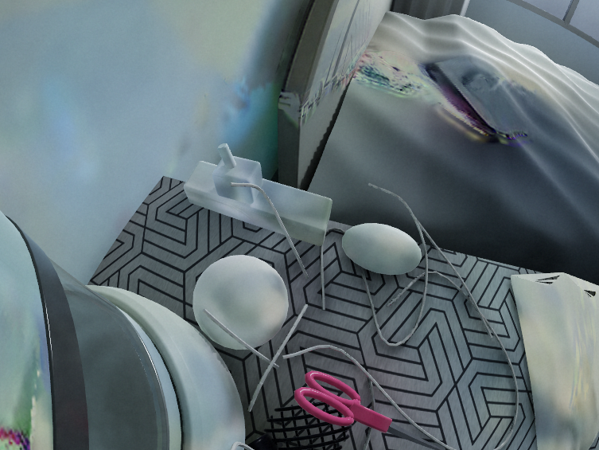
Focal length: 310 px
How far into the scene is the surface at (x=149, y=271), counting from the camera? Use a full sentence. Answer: The range from the camera to the surface at (x=149, y=271) is 282 mm.
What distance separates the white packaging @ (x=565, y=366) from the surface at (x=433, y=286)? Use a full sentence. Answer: The distance of the white packaging @ (x=565, y=366) from the surface at (x=433, y=286) is about 176 mm.
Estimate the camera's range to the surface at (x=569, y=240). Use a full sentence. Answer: The photo places the surface at (x=569, y=240) at a depth of 470 mm.
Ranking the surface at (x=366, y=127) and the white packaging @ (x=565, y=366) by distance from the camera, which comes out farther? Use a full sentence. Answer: Of the surface at (x=366, y=127) and the white packaging @ (x=565, y=366), the one farther from the camera is the surface at (x=366, y=127).
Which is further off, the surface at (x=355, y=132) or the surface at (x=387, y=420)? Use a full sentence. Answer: From the camera's viewpoint, the farther of the surface at (x=355, y=132) and the surface at (x=387, y=420) is the surface at (x=355, y=132).
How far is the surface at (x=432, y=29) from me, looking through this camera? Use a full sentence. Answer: The surface at (x=432, y=29) appears at a camera distance of 1176 mm.
